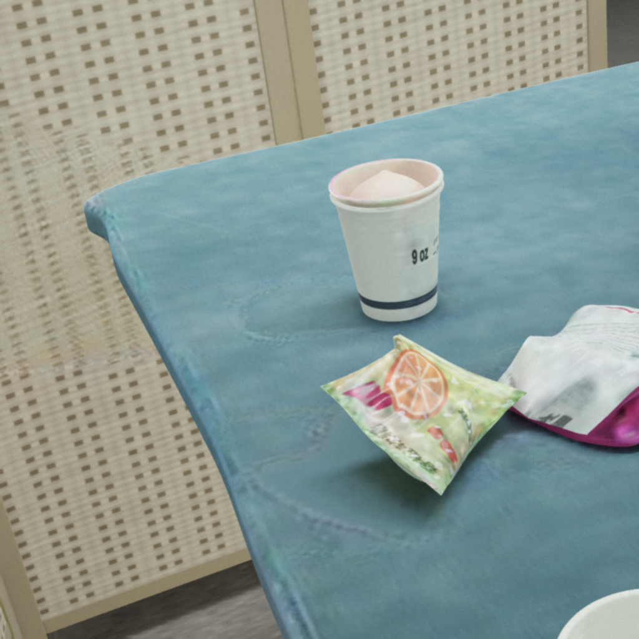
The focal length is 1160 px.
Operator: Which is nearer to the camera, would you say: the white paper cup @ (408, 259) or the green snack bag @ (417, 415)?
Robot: the green snack bag
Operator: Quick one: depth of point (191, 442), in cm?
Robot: 151.3cm
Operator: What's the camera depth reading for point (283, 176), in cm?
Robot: 104.5cm
